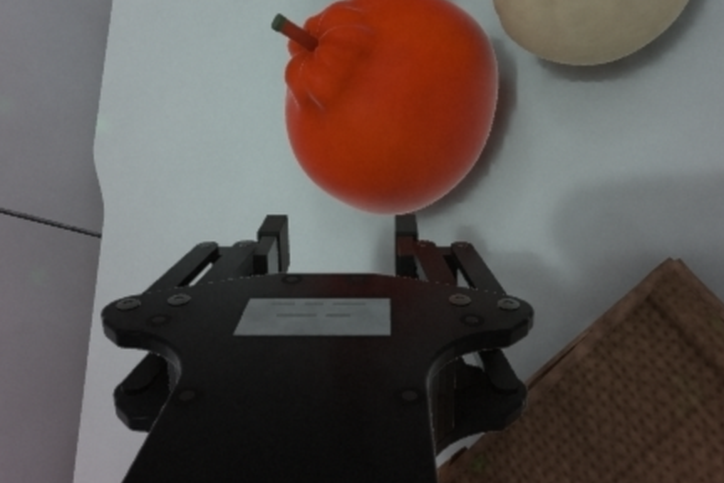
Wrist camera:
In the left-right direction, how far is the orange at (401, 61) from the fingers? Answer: 19 millimeters right
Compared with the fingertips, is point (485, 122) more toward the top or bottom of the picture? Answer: top
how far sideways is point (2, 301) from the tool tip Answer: 209 millimeters left
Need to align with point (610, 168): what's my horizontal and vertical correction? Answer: 91 millimeters right / 19 millimeters up
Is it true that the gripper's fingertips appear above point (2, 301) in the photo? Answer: yes
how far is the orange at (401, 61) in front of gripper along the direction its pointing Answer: 15 millimeters
